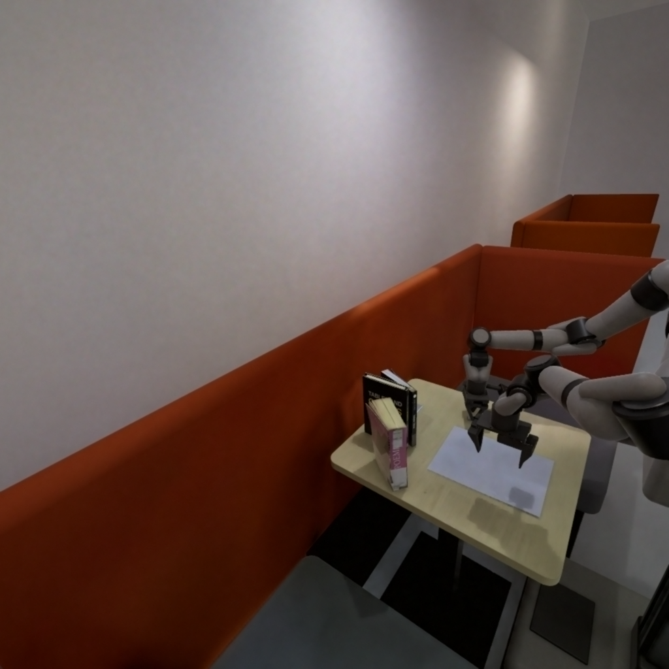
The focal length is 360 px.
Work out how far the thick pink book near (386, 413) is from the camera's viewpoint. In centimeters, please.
91.9

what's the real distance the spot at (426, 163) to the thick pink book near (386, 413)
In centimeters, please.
124.9

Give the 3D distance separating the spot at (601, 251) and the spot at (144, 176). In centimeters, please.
250.6

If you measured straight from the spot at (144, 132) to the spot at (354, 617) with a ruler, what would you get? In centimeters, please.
121.3

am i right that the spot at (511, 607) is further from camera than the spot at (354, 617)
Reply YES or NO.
YES

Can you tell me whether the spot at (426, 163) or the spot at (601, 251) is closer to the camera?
spot at (426, 163)

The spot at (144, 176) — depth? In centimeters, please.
72.7

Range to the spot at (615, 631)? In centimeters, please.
108.0

